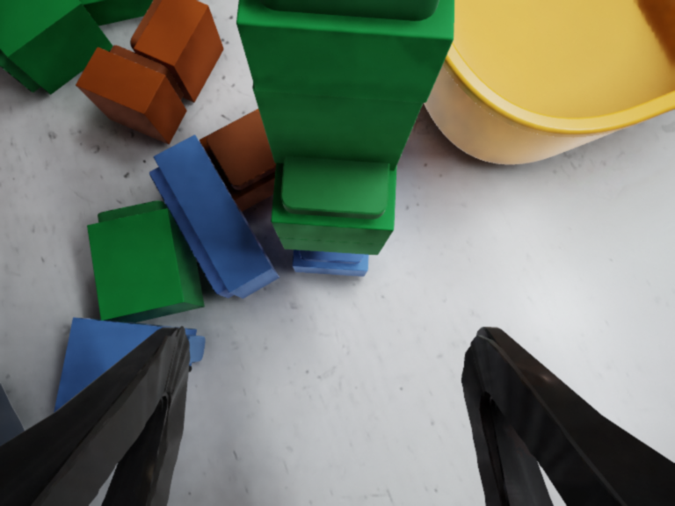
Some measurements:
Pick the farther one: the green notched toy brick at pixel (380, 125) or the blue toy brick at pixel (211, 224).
the blue toy brick
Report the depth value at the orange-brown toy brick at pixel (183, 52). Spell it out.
one hundred ninety-eight millimetres
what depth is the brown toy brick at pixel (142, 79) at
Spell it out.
one hundred ninety-four millimetres
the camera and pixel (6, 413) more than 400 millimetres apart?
no
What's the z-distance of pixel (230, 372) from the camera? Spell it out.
two hundred six millimetres
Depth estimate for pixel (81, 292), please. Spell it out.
two hundred ten millimetres
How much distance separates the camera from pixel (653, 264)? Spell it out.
two hundred nineteen millimetres
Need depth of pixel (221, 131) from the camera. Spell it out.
one hundred ninety-nine millimetres
